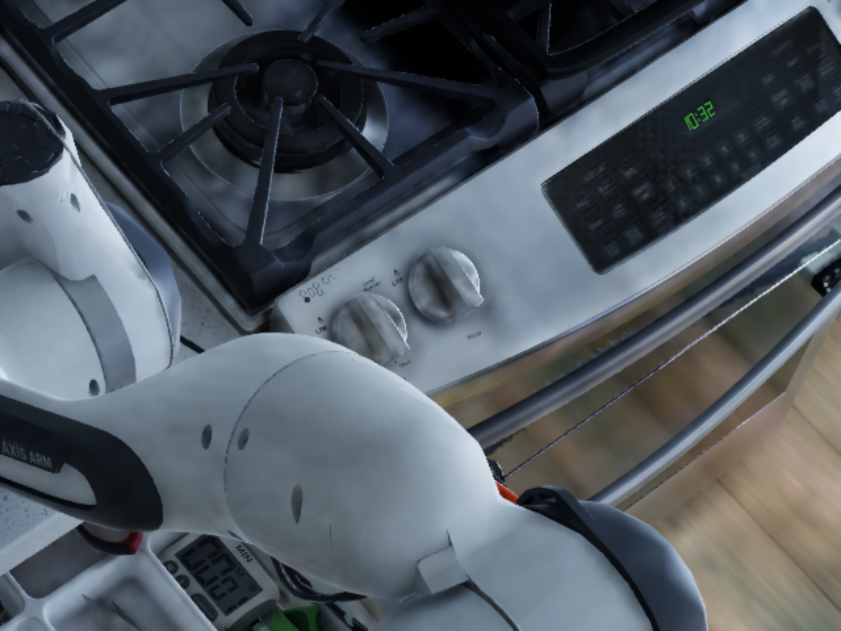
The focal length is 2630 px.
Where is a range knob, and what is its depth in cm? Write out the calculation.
Position in the image: (447, 287)
Edges: (427, 251), (461, 318)
Apparent size = √((461 - 427)² + (318 - 251)²) = 75 px
Real size ≈ 5.4 cm
Depth = focal length · real size / apparent size = 2630 · 5.4 / 75 = 189.4 cm
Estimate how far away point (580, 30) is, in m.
2.097
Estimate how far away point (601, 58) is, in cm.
196.0
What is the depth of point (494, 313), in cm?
191.4
